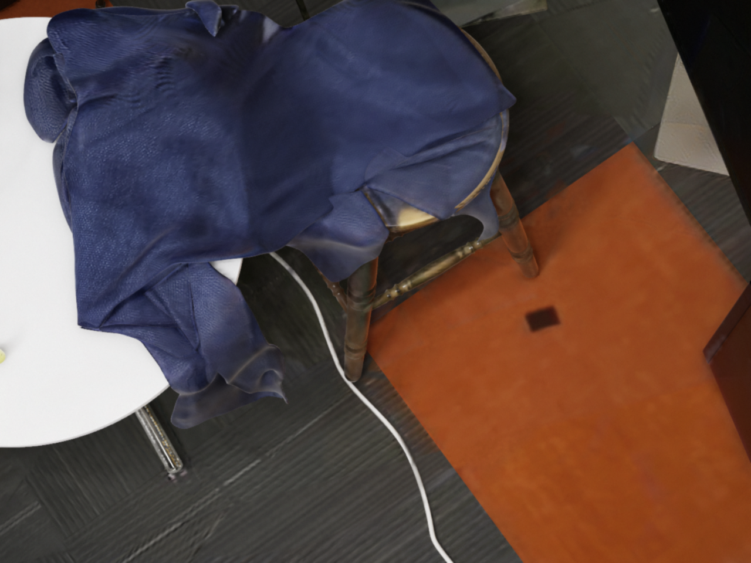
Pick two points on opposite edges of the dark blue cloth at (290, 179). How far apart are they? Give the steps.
Actual size: about 63.5 cm
Edges: (72, 233), (502, 128)
Apparent size = sqrt((502 - 72)^2 + (233 - 128)^2) = 443 px
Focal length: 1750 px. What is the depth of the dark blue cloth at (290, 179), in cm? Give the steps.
Depth = focal length * actual size / apparent size = 1750 * 63.5 / 443 = 250.8 cm
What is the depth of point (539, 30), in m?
3.196
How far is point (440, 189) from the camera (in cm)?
248.1
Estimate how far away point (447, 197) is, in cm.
248.0
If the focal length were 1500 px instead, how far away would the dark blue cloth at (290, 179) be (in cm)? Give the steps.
Depth = focal length * actual size / apparent size = 1500 * 63.5 / 443 = 215.0 cm
